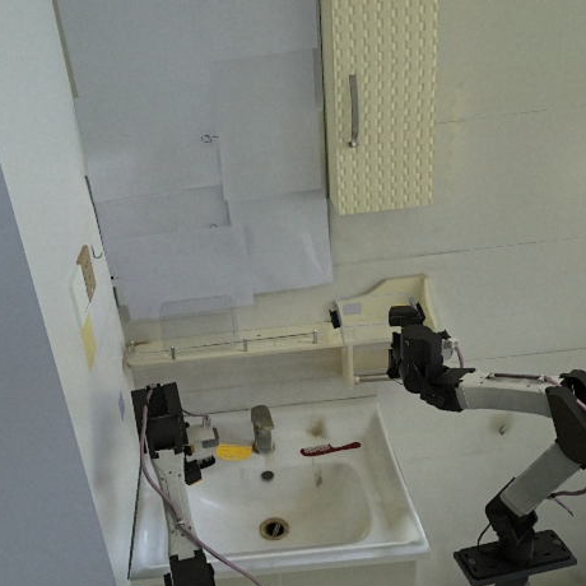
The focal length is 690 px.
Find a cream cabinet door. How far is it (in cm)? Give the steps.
Position in the image: (381, 133)
Edges: (334, 107), (435, 107)
Span in pixels = 435 - 334 = 101 px
True span: about 19.2 cm
Distance = focal length * true span / span in pixels = 690 * 19.2 / 101 = 131.2 cm
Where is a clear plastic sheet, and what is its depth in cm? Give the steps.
Position in the image: (185, 319)
Edges: (160, 325), (236, 317)
Span in pixels = sqrt((236 - 160)^2 + (325 - 317)^2) = 76 px
True span: about 17.6 cm
Distance = focal length * true span / span in pixels = 690 * 17.6 / 76 = 159.8 cm
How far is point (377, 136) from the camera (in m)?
1.337
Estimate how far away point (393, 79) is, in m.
1.286
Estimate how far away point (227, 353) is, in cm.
159.1
